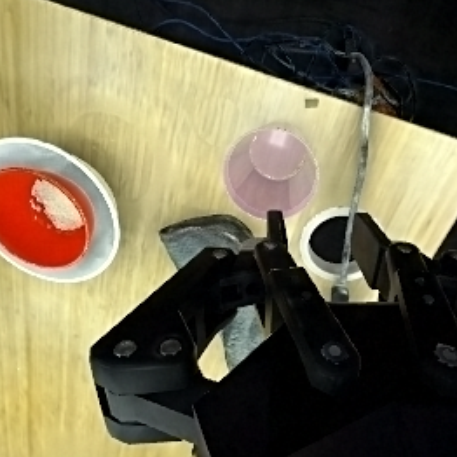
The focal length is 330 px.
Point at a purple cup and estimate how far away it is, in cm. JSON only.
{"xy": [276, 145], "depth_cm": 32.7}
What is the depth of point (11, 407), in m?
0.56
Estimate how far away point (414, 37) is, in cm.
95.0
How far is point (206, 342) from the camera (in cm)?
11.1
